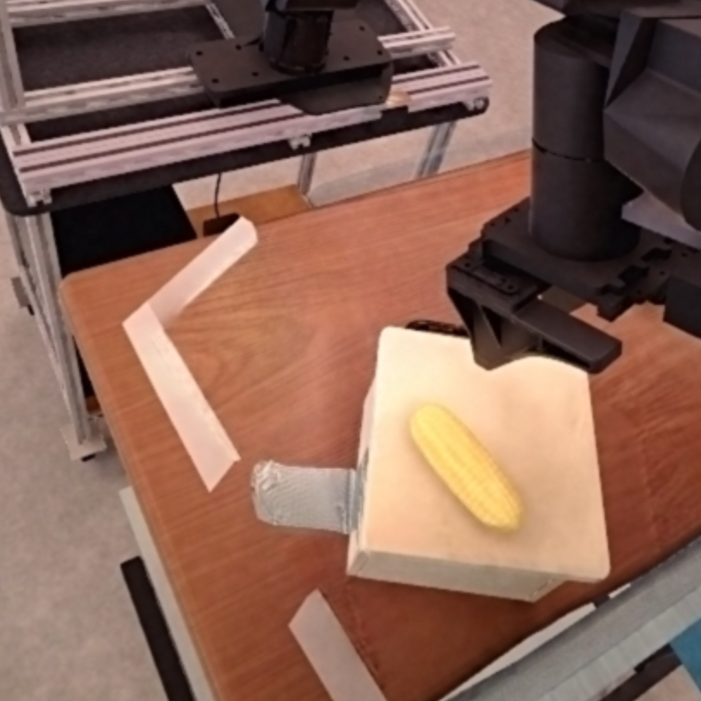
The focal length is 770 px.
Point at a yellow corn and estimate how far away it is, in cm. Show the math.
Pixel: (431, 433)
Opposite edges: (416, 406), (516, 528)
Span in the image = sqrt((516 - 416)^2 + (528 - 406)^2) = 158 px
True span ≈ 9.0 cm
Depth = focal length * true span / span in the image = 770 * 9.0 / 158 = 43.9 cm
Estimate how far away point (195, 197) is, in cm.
153.2
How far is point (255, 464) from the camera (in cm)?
55.1
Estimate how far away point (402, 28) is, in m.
0.949
